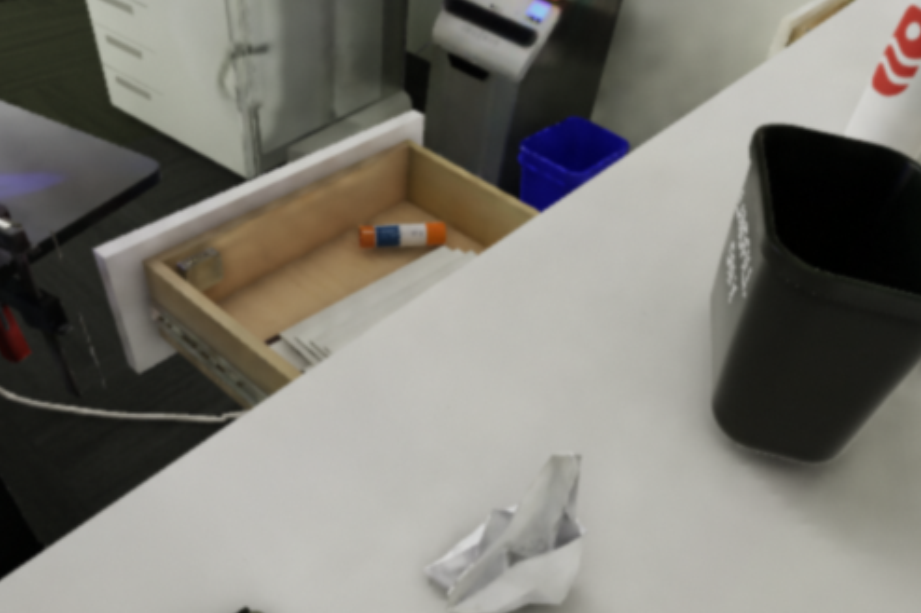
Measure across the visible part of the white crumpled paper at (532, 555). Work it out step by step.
Physical size ~ 5.7 cm
Edges: (492, 509), (566, 593)
Size in the image = sqrt((566 - 492)**2 + (593 - 509)**2) = 112 px
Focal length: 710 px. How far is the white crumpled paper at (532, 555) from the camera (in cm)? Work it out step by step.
Depth = focal length * physical size / size in the image = 710 * 5.7 / 112 = 36.1 cm
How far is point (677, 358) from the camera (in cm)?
56.7
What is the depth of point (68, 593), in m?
0.37
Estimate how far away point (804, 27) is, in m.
1.45
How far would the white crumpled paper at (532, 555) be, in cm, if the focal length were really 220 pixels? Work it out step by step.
Depth = focal length * physical size / size in the image = 220 * 5.7 / 112 = 11.2 cm
